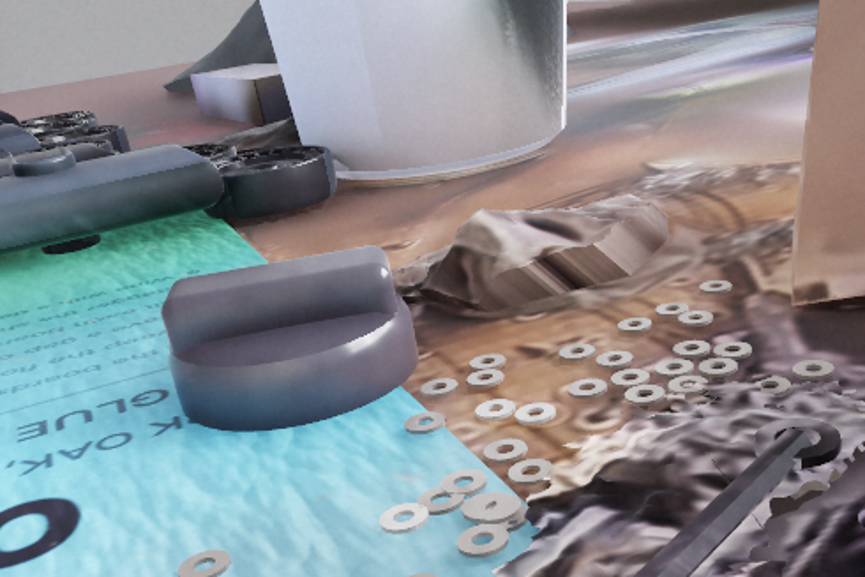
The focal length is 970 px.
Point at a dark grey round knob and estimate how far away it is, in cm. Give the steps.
Pixel: (256, 378)
Edges: (167, 364), (412, 322)
Apparent size = √((412 − 167)² + (364 − 322)²) = 249 px
Physical size ≈ 6.0 cm
Distance from the camera = focal length × physical size ÷ apparent size = 970 × 6.0 ÷ 249 = 23.4 cm
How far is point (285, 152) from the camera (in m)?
0.485
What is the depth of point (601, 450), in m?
0.193
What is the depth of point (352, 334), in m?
0.234
